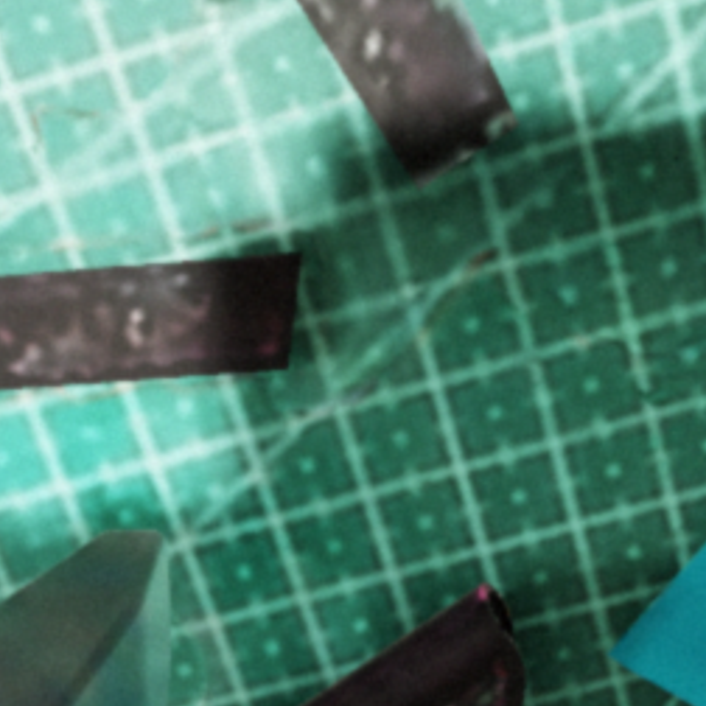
<question>I'd like the distance from the camera to pixel x=275, y=203. (Unit: mm)</question>
<answer>165</answer>
<question>What distance separates pixel x=261, y=289 from the camera? (Unit: mm)</question>
<answer>165</answer>
<question>Let me know the depth of pixel x=525, y=357. (Unit: mm)</question>
<answer>171</answer>
<question>From where this photo was taken, how far away is pixel x=29, y=360? (Unit: mm)</question>
<answer>168</answer>
<question>distance from camera to pixel x=9, y=544? (Unit: mm)</question>
<answer>178</answer>
<question>does pixel x=231, y=65 exceed 400 mm in distance from the camera
(Y/N)</question>
<answer>N</answer>
<question>Report the depth value at pixel x=572, y=270. (Unit: mm)</question>
<answer>168</answer>
